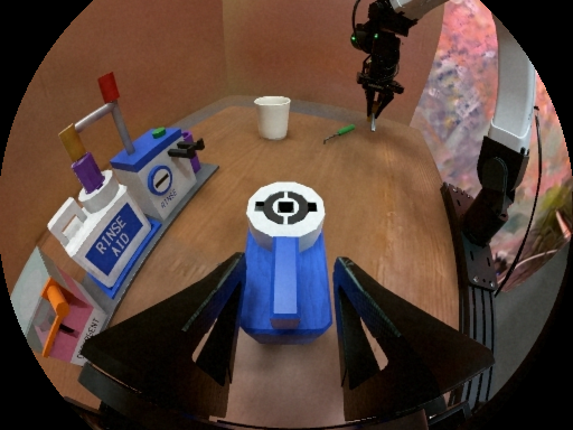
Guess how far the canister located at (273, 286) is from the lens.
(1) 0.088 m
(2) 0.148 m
1
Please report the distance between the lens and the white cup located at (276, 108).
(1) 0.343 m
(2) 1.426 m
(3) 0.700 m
1
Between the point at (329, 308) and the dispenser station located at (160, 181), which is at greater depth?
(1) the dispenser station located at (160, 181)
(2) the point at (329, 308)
1
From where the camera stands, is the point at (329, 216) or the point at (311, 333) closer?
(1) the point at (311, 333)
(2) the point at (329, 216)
1
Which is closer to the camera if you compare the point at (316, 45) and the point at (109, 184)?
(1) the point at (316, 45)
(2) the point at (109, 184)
2
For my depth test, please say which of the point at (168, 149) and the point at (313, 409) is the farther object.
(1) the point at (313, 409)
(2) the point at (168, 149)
2
